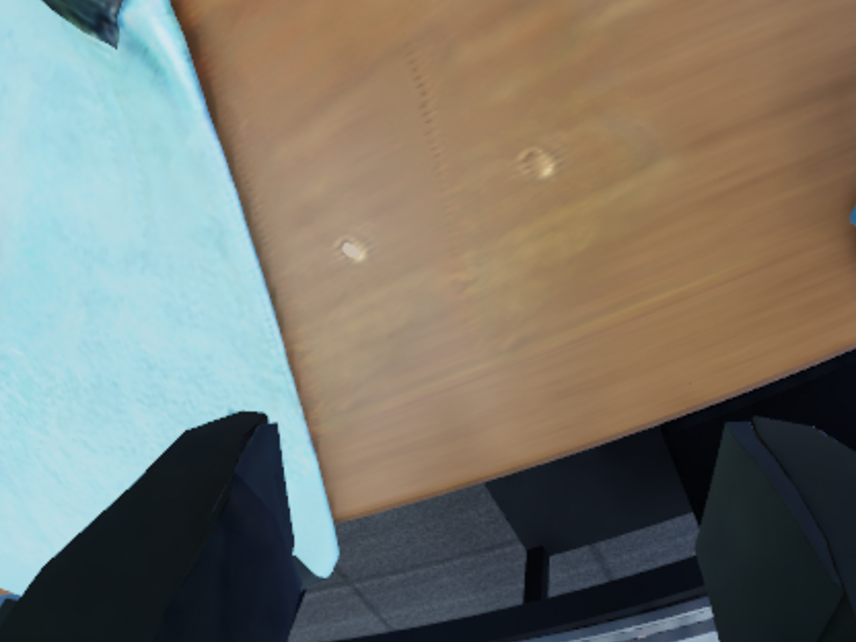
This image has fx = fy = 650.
Operator: To line the hand up with the spot at pixel (x=83, y=112), how far left or right, and how far up or down in inches? Roughly is fine.
Robot: 4 in left, then 1 in up
Operator: How far does the arm still need to advance before the fingertips are even with the spot at pixel (x=118, y=149) in inches? Roughly is fine.
Robot: 4 in
Operator: Where does the spot at pixel (x=118, y=149) lie vertically with respect to the gripper's line of approach, according to the wrist camera in inches? Roughly is fine.
Robot: 1 in up
Operator: Along the approach direction, how far is the spot at pixel (x=83, y=112) past the fingertips in inches? Roughly is fine.
Robot: 4 in
Operator: teleop check: sideways distance from claw to the spot at pixel (x=118, y=149) in inches? Roughly is fine.
Robot: 4 in left
